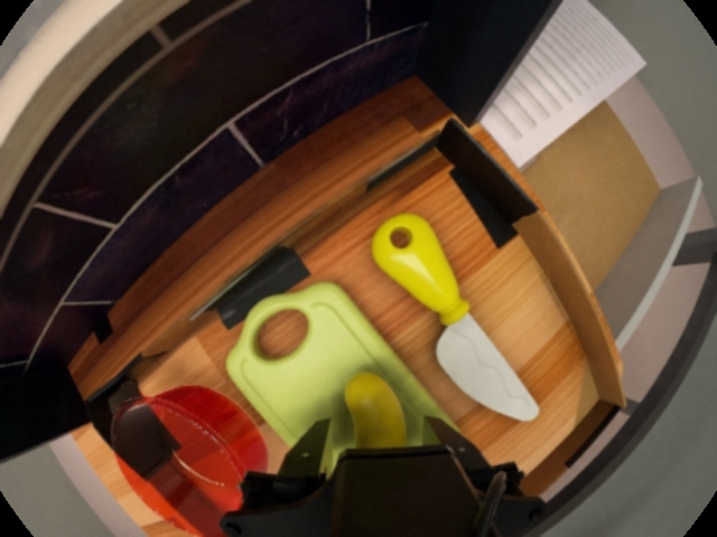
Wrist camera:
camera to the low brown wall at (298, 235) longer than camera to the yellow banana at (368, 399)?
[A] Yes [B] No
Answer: [A] Yes
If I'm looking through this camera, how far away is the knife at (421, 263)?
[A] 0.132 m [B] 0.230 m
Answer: [A] 0.132 m
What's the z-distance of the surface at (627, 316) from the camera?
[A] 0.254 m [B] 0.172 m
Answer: [B] 0.172 m
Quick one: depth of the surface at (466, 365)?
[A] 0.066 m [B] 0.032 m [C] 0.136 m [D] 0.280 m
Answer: [C] 0.136 m
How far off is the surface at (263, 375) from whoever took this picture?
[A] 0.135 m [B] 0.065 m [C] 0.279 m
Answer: [A] 0.135 m
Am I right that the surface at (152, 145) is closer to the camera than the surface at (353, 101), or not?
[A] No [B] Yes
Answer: [B] Yes
